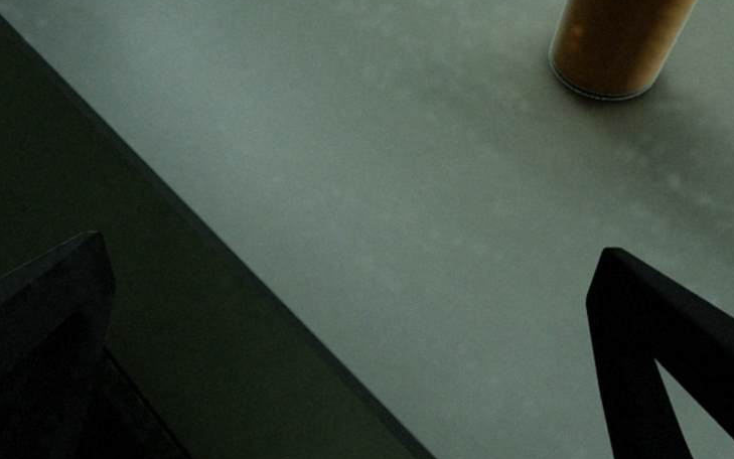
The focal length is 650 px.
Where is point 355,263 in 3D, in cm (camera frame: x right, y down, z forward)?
(-0.6, 1.7, 33.5)

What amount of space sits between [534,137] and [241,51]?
0.631ft

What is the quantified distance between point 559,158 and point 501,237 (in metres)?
0.066

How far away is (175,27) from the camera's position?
1.416 ft

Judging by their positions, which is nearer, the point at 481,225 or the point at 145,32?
the point at 481,225

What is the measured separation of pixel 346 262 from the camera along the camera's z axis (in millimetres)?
335

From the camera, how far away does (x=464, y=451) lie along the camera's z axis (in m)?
0.285

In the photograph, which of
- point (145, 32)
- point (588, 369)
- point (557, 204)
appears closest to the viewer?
point (588, 369)

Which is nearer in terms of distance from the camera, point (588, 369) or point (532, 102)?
point (588, 369)

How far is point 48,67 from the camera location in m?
0.415

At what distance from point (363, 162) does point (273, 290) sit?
0.094m

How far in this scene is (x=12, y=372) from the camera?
885 mm

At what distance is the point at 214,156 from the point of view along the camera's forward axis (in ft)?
1.218

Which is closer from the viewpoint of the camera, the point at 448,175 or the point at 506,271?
the point at 506,271

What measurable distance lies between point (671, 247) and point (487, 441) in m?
0.146

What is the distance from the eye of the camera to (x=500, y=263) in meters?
0.337

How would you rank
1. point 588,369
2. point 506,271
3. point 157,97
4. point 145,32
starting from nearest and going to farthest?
point 588,369 < point 506,271 < point 157,97 < point 145,32

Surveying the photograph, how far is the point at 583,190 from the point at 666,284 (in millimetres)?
276

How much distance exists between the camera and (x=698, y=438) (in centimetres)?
29.1

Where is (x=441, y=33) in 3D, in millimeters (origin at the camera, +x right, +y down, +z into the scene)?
(49, -129, 433)

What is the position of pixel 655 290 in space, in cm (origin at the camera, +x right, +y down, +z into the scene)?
(4.2, 0.9, 9.8)

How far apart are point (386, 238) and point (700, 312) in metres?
0.256

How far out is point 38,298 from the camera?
0.305 feet
